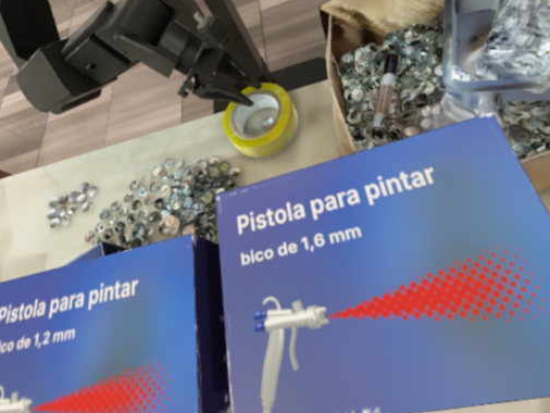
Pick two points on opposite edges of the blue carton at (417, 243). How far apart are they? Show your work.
True span ≈ 12.9 cm
Opposite edges: (404, 138), (438, 410)
Span in the image = √((438 − 404)² + (410 − 138)²) = 274 px
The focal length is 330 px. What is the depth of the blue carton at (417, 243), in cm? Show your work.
Depth = focal length × true span / span in the image = 330 × 12.9 / 274 = 15.5 cm
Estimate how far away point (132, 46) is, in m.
0.424
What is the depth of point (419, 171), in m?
0.179
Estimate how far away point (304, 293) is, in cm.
17.3
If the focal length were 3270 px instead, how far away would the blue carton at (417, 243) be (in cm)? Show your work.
Depth = focal length × true span / span in the image = 3270 × 12.9 / 274 = 154.0 cm
